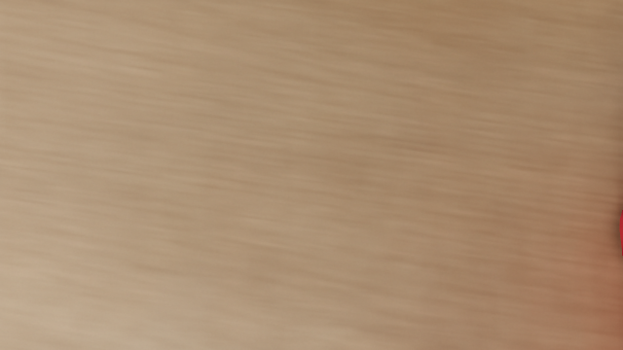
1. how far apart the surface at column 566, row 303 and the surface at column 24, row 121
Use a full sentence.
As the crow flies, the surface at column 566, row 303 to the surface at column 24, row 121 is 8.4 inches.
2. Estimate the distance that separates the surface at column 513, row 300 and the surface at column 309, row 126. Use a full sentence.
distance from the surface at column 513, row 300 to the surface at column 309, row 126 is roughly 3.9 inches
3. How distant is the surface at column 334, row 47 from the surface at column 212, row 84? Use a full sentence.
The estimated distance from the surface at column 334, row 47 to the surface at column 212, row 84 is 1.9 inches.
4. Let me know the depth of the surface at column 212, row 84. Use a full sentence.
Along the camera's viewing axis, the surface at column 212, row 84 is 9.7 inches out.
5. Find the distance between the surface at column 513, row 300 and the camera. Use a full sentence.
From the lens, the surface at column 513, row 300 is about 9.6 inches away.
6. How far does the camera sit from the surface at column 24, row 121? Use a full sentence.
As far as I can tell, the surface at column 24, row 121 is 9.7 inches from the camera.
